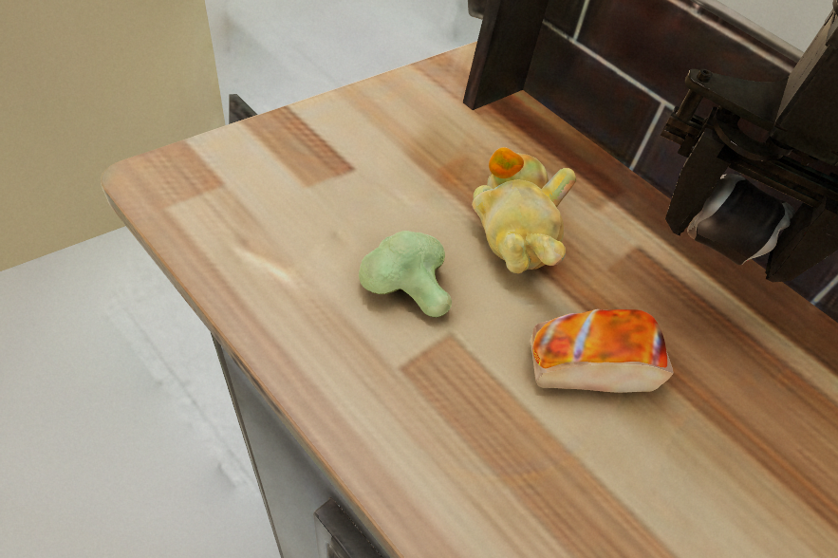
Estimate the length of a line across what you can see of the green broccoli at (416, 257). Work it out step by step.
True size ≈ 2.7 cm
Endpoints: (403, 291), (426, 234)
Size in pixels = √((426 − 403)² + (291 − 234)²) = 61 px
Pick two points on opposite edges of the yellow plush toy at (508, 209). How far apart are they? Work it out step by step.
True size ≈ 4.4 cm
Endpoints: (471, 204), (561, 217)
Size in pixels = √((561 − 471)² + (217 − 204)²) = 91 px
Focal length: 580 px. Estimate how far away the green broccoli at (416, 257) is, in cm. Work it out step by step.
Distance = focal length × true size / size in pixels = 580 × 2.7 / 61 = 25.7 cm
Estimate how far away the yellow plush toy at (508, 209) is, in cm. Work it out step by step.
Distance = focal length × true size / size in pixels = 580 × 4.4 / 91 = 28.0 cm
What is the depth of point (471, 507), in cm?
21.1
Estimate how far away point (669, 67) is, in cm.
30.6
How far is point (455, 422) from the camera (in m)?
0.230
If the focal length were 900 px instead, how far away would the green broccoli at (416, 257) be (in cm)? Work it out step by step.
Distance = focal length × true size / size in pixels = 900 × 2.7 / 61 = 39.8 cm
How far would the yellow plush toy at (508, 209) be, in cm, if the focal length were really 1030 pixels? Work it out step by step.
Distance = focal length × true size / size in pixels = 1030 × 4.4 / 91 = 49.8 cm
